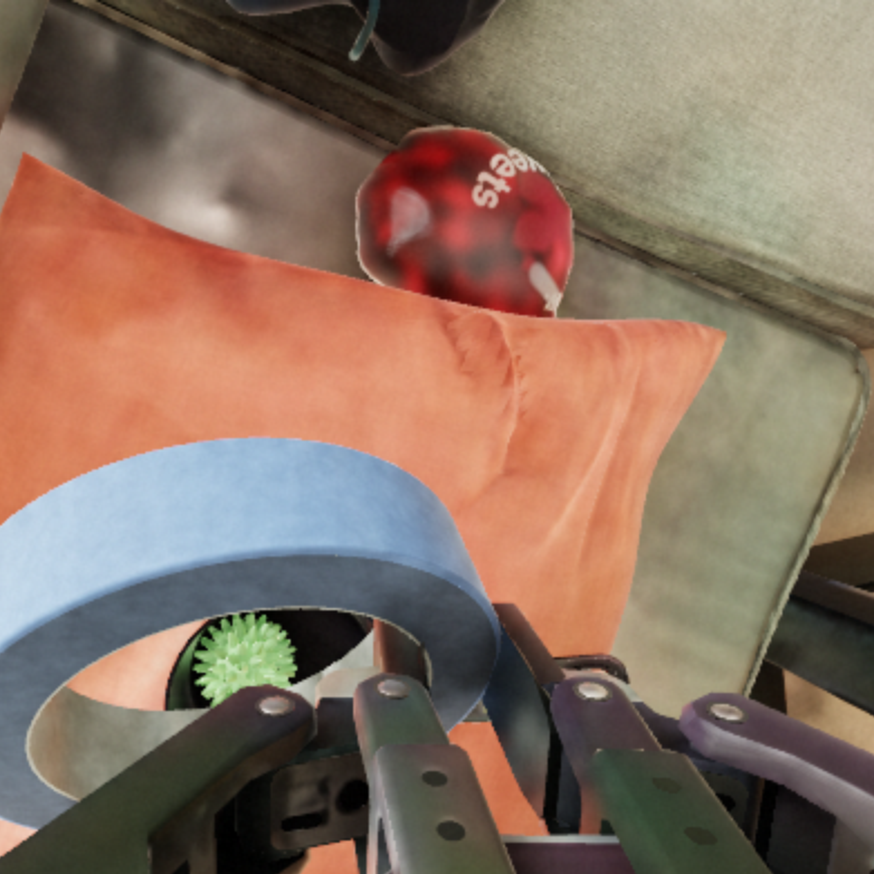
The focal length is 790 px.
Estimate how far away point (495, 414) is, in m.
0.322
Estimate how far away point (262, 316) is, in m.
0.328
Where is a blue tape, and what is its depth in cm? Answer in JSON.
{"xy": [222, 501], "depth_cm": 11.9}
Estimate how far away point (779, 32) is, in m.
0.447
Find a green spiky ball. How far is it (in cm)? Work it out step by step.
Position in the image: (247, 642)
Endpoints: (194, 667), (290, 643)
Apparent span = √((290 - 194)² + (667 - 643)²) = 99 px
Actual span ≈ 3.6 cm
Distance = focal length · actual span / apparent span = 790 · 3.6 / 99 = 28.7 cm
